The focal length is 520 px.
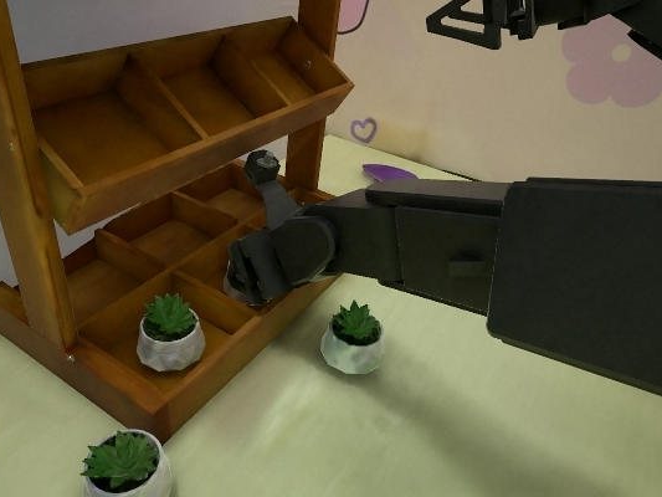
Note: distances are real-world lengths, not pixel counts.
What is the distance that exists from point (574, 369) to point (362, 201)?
33.4cm

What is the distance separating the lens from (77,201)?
0.355 m

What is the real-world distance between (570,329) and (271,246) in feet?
1.024

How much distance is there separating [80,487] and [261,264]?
0.234m

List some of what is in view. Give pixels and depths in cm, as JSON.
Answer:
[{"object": "succulent", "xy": [176, 344], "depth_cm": 47.8}]

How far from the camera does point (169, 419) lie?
43.1cm

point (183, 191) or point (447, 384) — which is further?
point (183, 191)

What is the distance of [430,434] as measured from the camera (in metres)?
0.482

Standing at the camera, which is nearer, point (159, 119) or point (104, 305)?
point (159, 119)

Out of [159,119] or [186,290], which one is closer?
[159,119]

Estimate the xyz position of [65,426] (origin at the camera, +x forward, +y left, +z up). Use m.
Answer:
(0.441, 0.230, -0.155)

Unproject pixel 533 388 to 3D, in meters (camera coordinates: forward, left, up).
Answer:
(0.545, -0.207, -0.143)

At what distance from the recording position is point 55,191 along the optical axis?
0.365 m

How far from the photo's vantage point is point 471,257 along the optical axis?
322mm

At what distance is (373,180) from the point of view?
914mm

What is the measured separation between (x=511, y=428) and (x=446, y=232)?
263 millimetres

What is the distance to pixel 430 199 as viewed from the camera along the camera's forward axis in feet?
1.130

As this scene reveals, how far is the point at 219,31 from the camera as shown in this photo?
0.541m
